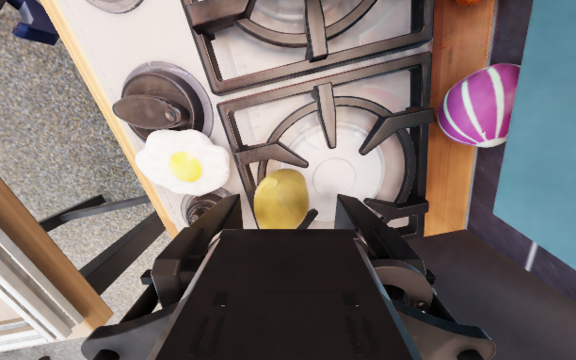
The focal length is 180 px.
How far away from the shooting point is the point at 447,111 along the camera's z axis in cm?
11.7

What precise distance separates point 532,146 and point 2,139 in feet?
4.154

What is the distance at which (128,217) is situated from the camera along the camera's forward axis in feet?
2.543

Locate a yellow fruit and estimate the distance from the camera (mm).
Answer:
[282, 201], 97 mm

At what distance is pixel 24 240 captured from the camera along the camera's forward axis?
0.600 ft

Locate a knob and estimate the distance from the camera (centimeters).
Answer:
[172,108], 10.3 centimeters

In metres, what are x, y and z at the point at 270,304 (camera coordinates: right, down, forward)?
(-0.002, 0.015, 0.022)

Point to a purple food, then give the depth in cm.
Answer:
(488, 119), 10.1 cm

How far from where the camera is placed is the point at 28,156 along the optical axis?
678mm

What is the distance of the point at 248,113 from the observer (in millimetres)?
125

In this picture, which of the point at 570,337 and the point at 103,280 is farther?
the point at 103,280

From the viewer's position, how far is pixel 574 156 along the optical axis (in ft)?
0.239

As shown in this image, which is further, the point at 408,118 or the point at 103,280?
the point at 103,280

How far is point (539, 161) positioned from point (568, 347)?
0.098 metres

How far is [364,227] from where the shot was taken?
0.073 m

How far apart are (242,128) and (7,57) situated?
999 mm

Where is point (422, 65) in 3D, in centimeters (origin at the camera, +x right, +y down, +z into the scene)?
(8.0, -6.8, 10.7)

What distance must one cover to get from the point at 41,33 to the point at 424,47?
0.333 meters

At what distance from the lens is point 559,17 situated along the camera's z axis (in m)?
0.070

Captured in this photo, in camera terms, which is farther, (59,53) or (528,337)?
(59,53)
